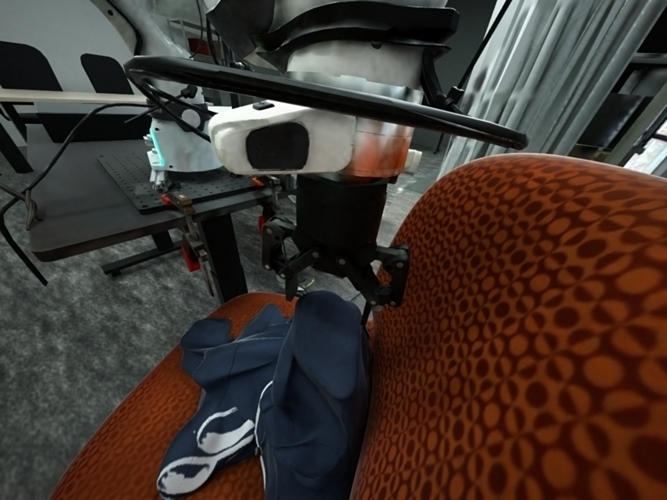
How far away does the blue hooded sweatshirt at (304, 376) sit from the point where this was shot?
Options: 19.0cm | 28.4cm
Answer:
28.4cm
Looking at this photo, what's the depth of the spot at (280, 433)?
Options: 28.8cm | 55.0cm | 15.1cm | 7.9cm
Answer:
28.8cm
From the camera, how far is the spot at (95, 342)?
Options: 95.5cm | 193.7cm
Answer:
95.5cm
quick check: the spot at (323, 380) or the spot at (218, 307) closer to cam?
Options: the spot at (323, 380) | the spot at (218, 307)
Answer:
the spot at (323, 380)
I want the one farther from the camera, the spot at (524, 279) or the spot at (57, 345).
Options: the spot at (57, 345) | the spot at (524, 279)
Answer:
the spot at (57, 345)
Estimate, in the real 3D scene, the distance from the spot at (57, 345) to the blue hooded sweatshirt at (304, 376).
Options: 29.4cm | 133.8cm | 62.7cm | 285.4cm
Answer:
133.8cm
